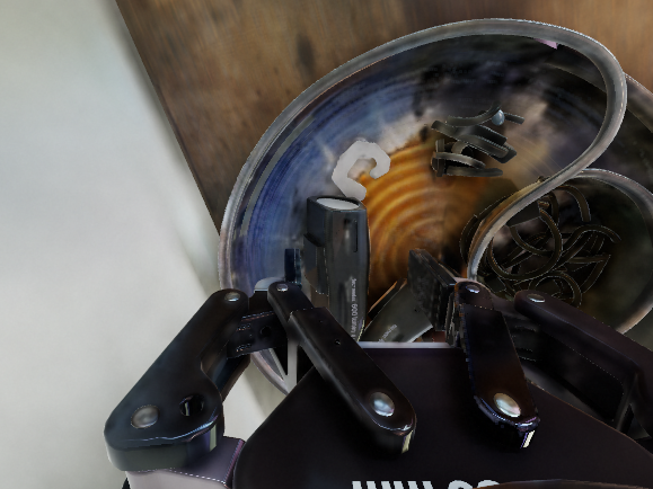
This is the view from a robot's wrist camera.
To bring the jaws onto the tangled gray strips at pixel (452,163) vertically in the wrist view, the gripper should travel 1.8 inches up.
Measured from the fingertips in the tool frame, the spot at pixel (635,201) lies 5.8 inches right, 1.2 inches up and 0.4 inches forward.
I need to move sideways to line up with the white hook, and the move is 0.4 inches right.
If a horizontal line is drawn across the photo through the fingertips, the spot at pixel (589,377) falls below it.
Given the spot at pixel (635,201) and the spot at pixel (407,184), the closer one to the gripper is the spot at pixel (407,184).
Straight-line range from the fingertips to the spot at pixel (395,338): 3.0 inches.
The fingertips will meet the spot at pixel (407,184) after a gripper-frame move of 1.7 inches right, 1.2 inches up and 2.1 inches forward.
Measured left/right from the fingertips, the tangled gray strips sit 2.5 inches right.
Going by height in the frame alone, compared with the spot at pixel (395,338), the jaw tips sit higher.
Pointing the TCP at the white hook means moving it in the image up.
